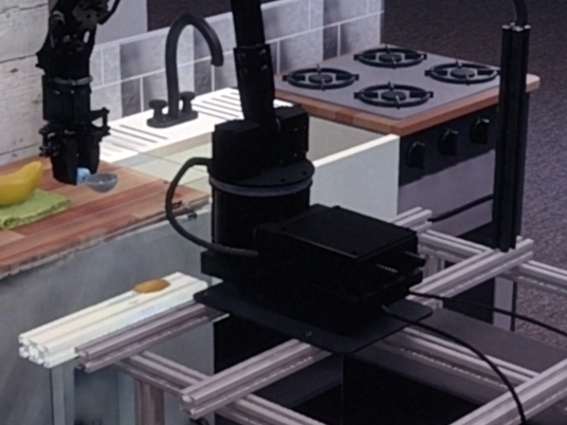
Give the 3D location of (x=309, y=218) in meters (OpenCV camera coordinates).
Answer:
(0.023, 0.005, 1.447)

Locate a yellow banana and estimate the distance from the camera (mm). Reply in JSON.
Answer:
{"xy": [24, 185], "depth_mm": 1687}

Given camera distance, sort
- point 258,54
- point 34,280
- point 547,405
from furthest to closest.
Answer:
1. point 34,280
2. point 258,54
3. point 547,405

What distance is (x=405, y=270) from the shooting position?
142.1 centimetres

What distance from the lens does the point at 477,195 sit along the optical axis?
2169 millimetres

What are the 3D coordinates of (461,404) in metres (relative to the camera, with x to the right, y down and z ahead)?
(0.164, 0.176, 1.481)

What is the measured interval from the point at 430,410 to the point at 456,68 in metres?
0.814

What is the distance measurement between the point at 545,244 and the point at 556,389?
1736mm

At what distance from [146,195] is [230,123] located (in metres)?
0.325

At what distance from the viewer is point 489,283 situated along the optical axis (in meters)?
2.251

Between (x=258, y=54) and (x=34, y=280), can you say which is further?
(x=34, y=280)

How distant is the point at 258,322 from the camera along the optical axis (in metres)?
1.434

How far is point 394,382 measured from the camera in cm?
153.1

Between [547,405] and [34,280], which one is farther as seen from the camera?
[34,280]

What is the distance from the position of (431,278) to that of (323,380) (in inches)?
21.51

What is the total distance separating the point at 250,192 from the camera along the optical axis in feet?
4.698

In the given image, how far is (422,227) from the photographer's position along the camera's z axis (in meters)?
1.714

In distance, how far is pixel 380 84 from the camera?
214.4cm
